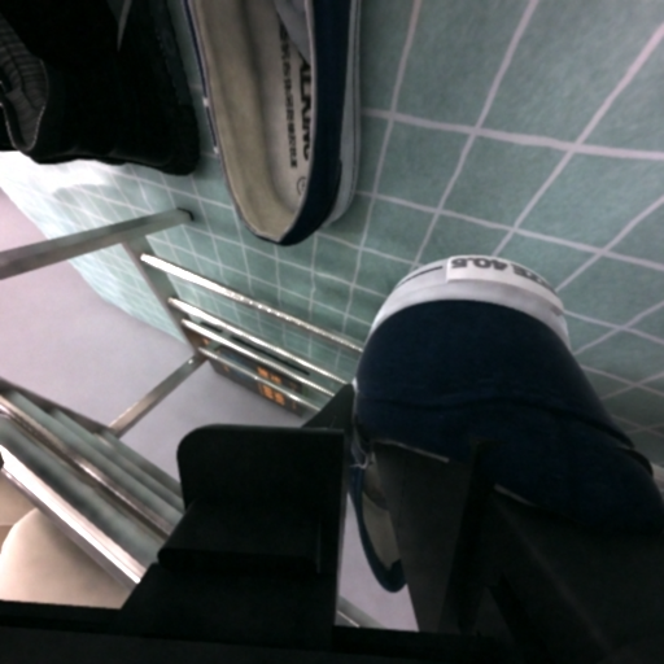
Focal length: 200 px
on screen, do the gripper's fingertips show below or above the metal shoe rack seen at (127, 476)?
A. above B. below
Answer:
A. above
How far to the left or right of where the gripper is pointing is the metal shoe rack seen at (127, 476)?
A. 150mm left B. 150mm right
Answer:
A. 150mm left
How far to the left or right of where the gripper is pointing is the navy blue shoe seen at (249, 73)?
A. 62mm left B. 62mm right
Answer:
A. 62mm left
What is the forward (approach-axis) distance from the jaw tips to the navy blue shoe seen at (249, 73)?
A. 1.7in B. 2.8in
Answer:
A. 1.7in
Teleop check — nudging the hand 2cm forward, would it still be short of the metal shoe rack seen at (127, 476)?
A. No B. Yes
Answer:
A. No
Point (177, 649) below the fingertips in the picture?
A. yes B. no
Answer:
A. yes
